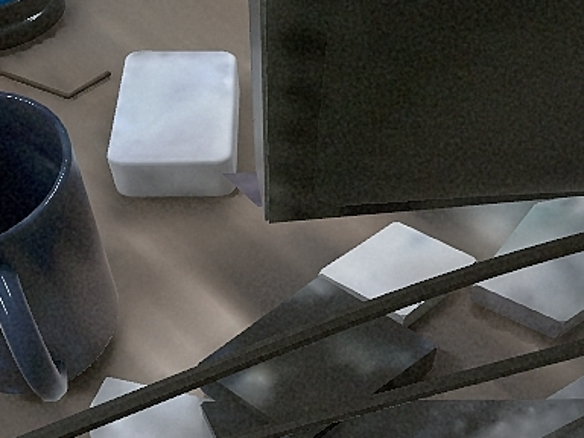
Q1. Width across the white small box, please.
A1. Roughly 6.8 centimetres

